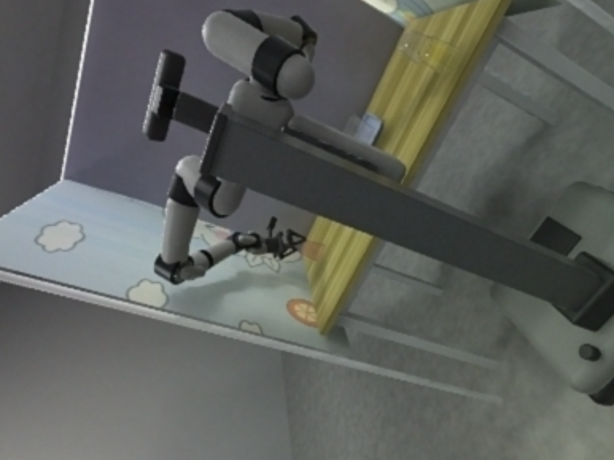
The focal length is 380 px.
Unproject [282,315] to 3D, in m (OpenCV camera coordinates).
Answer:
(-0.081, 0.285, 1.213)

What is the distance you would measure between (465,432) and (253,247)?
109.7 centimetres

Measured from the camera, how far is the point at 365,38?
4.662 feet

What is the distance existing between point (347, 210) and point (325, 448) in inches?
87.39

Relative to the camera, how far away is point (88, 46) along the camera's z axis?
1.292 metres

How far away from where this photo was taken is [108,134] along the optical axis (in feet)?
4.633

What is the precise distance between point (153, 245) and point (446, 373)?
1322 millimetres

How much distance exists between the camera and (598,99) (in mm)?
1009

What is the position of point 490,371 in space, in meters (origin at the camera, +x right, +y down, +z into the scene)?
(0.713, 0.556, 1.408)

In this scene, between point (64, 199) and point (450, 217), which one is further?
point (64, 199)

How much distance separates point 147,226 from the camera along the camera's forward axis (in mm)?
1378

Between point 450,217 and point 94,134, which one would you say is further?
point 94,134

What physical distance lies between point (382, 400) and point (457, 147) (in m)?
1.485

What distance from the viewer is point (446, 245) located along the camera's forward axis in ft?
2.573

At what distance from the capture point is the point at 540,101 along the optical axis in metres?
1.696

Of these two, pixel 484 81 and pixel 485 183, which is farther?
pixel 485 183

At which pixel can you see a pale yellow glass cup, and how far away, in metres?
(436,51), 0.957 metres

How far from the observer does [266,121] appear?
78.3 centimetres
